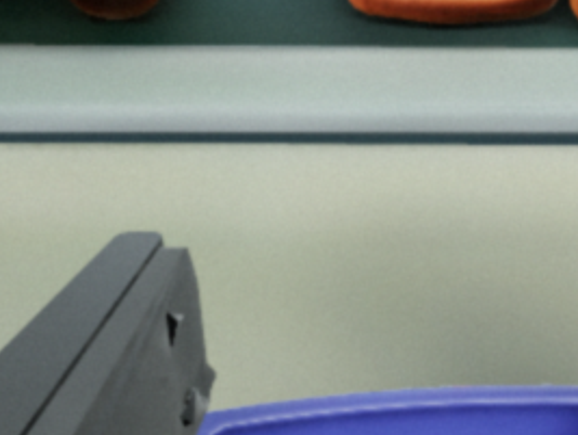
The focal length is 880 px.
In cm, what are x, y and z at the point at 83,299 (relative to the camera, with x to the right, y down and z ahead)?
(-1.4, 0.6, 6.1)

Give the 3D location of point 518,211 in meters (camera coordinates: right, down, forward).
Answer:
(0.077, -0.002, 0.288)

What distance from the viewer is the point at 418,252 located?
0.279 meters

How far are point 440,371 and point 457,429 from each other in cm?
6.1

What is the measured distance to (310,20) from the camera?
0.371 metres

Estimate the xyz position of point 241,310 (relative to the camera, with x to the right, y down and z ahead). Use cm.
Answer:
(-1.4, 2.9, 26.9)

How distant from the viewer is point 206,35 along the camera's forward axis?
368 millimetres

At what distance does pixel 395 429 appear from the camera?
0.186 metres

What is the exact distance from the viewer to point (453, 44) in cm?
35.5

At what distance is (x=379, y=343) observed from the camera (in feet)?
0.839

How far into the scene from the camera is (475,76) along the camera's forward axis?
13.16 inches

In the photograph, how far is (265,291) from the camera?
273mm

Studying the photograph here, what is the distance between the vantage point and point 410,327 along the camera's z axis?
0.259 m
